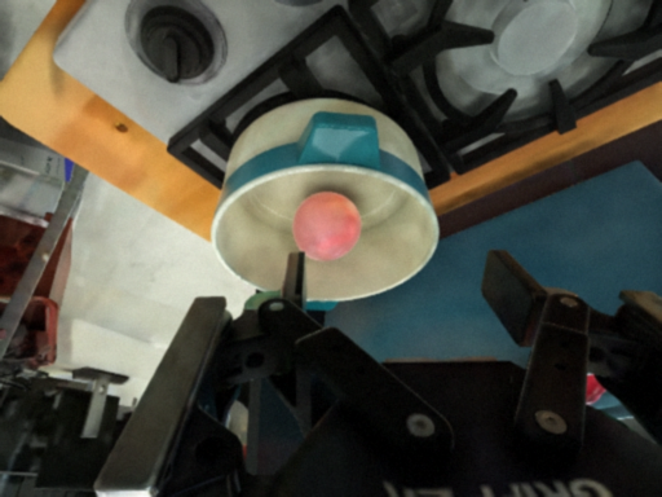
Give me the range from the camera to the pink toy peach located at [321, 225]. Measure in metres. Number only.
0.235
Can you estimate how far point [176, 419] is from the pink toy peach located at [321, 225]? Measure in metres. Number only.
0.168
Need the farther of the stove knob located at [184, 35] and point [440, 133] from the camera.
point [440, 133]
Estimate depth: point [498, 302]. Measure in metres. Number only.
0.153
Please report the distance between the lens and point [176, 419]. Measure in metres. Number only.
0.076
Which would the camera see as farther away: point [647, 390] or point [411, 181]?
point [411, 181]
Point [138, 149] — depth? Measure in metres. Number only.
0.280
